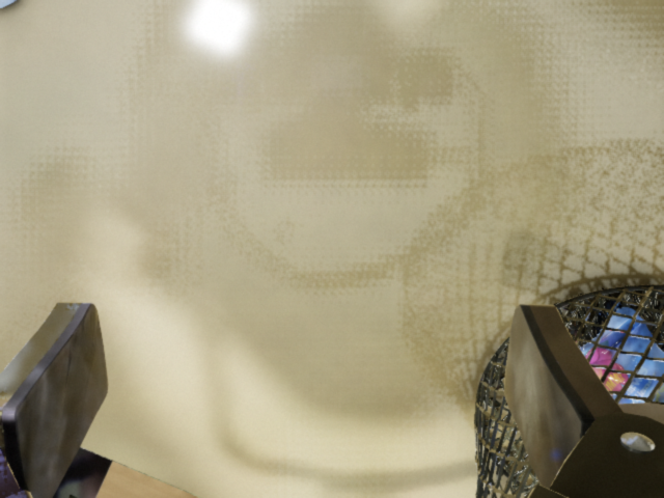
How far do you reckon the point at (303,475) is from the black mesh basket located at (600,300)? Report lengths in millimetres. Leave out the unit.
151

distance from camera to the point at (550,129)? Report lengths in millimetres. Leave out the unit.
256

For the log: distance between the point at (388,132) and the point at (257,251)? Report lengths in millimetres. Leave out the unit.
69

Distance of the black mesh basket located at (600,300) from the lens? Report lengths in millimetres. Leave out the unit.
275

what is distance between the point at (550,129) and the point at (610,202)
Report lengths in millimetres. Leave out the unit.
38

how far past the point at (257,251) is the point at (303,475), depth-wise
Report lengths in millimetres. Leave out the unit.
43

What's the straight distance from the point at (487,78) over to the point at (452,155)? Report lengths in millimetres. Leave out the unit.
30

